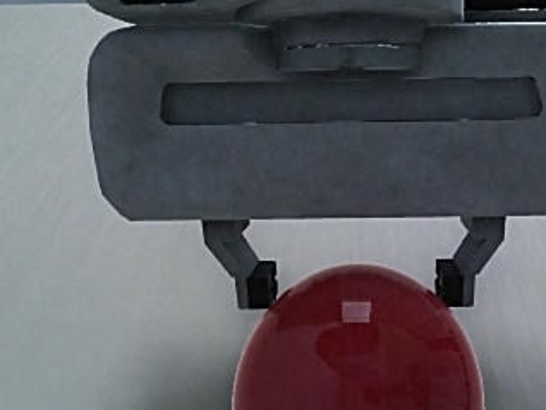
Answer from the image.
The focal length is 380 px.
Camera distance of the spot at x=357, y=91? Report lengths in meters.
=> 0.138
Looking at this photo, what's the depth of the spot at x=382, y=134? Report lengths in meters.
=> 0.138
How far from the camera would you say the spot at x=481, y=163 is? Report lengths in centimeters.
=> 13.0
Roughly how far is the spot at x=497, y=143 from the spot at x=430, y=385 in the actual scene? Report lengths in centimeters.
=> 8.8
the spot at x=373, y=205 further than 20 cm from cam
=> no
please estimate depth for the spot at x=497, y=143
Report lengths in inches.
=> 5.0
